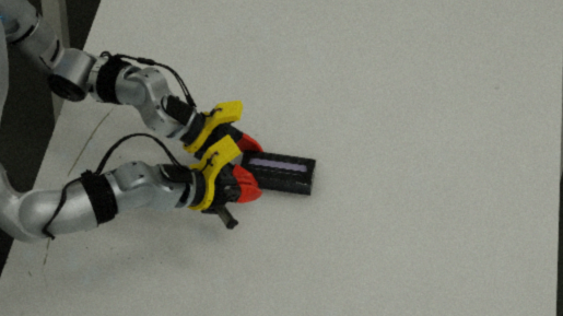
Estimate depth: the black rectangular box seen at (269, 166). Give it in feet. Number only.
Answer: 7.2
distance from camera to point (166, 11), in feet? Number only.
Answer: 8.1
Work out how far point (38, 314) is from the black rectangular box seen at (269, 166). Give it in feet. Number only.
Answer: 1.4
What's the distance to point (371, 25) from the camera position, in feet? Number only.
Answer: 8.1
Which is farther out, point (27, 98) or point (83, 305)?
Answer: point (27, 98)
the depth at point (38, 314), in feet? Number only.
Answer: 6.7
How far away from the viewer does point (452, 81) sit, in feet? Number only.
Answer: 7.8
